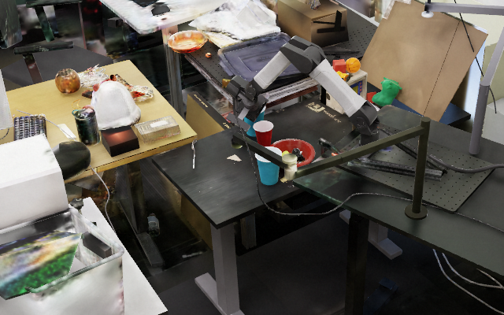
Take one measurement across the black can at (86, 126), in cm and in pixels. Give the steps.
Real span ≈ 15.0 cm
Edges: (82, 108), (91, 146)
Span in the image = sqrt((91 - 82)^2 + (146 - 108)^2) = 39 px
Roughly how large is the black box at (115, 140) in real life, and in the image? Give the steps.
Real span ≈ 13.0 cm
Edges: (103, 144), (135, 134)
Span in the image = sqrt((135 - 103)^2 + (144 - 134)^2) = 34 px
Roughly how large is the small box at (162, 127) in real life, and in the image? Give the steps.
Real span ≈ 15.7 cm
Edges: (138, 134), (177, 123)
Span in the image = sqrt((177 - 138)^2 + (134 - 123)^2) = 41 px
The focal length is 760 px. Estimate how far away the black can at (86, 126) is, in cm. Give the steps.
Distance from the camera = focal length * real span / span in the image = 760 * 15.0 / 39 = 292.3 cm
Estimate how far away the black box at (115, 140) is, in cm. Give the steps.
Distance from the camera = focal length * real span / span in the image = 760 * 13.0 / 34 = 290.6 cm
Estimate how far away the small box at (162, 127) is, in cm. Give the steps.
Distance from the camera = focal length * real span / span in the image = 760 * 15.7 / 41 = 291.0 cm
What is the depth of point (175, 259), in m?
3.531
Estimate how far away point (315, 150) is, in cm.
292.4
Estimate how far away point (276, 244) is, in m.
3.594
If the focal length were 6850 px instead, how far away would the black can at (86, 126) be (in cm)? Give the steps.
Distance from the camera = focal length * real span / span in the image = 6850 * 15.0 / 39 = 2634.6 cm
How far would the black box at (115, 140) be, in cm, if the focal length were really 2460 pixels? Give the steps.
Distance from the camera = focal length * real span / span in the image = 2460 * 13.0 / 34 = 940.6 cm
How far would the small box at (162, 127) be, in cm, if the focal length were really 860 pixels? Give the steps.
Distance from the camera = focal length * real span / span in the image = 860 * 15.7 / 41 = 329.3 cm
